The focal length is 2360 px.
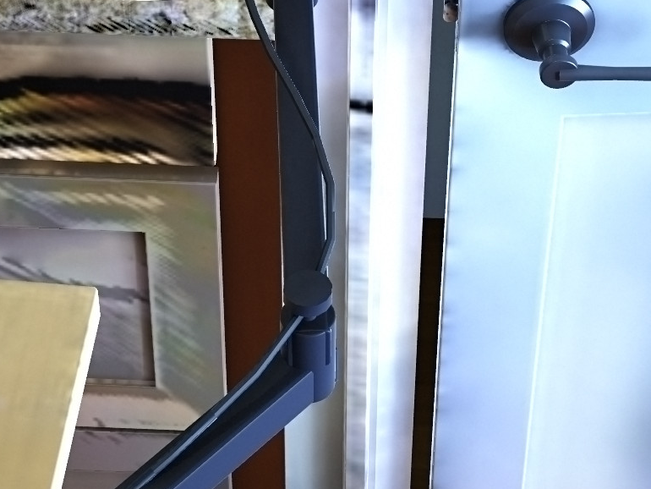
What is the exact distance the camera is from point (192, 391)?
1.902 m

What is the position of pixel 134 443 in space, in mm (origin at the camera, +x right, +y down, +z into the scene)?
(-159, 165, 1955)

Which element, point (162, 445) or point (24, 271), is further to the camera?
point (162, 445)

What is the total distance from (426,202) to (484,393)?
0.822 metres

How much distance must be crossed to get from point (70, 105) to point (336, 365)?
642mm

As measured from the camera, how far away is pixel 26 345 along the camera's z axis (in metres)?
1.438

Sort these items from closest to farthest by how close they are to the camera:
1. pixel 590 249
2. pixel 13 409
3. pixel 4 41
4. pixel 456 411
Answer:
1. pixel 13 409
2. pixel 4 41
3. pixel 590 249
4. pixel 456 411

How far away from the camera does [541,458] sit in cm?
194.4

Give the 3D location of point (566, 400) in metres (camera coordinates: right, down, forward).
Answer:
(0.194, 0.125, 1.889)

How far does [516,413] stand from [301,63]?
77.7 centimetres

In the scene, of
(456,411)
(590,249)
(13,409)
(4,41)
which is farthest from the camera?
(456,411)

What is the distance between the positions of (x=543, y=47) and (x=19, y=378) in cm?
41.2

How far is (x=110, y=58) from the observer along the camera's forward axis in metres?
1.634

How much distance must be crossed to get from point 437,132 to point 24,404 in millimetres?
1236

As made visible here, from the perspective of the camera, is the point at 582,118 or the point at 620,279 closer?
the point at 582,118

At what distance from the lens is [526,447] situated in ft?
6.296

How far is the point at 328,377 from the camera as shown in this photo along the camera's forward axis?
3.504ft

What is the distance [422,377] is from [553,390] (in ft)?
2.149

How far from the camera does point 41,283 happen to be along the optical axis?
147.2 cm

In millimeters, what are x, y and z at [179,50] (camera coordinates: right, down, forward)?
(-101, -134, 1625)

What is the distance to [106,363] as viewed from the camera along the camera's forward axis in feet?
6.207

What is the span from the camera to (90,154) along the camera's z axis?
5.592 ft

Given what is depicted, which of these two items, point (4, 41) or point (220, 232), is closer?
point (4, 41)
